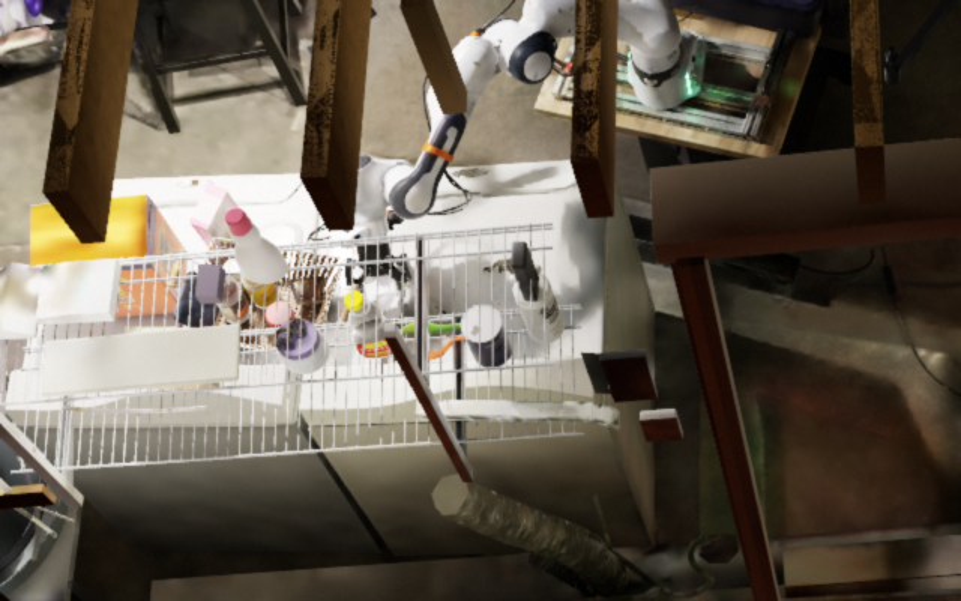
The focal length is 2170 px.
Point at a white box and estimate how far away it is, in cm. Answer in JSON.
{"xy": [80, 301], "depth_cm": 428.9}
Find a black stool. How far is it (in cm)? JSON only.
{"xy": [269, 45], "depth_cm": 614.6}
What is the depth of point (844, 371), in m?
5.68
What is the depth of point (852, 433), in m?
5.61
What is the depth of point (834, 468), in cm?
557.4
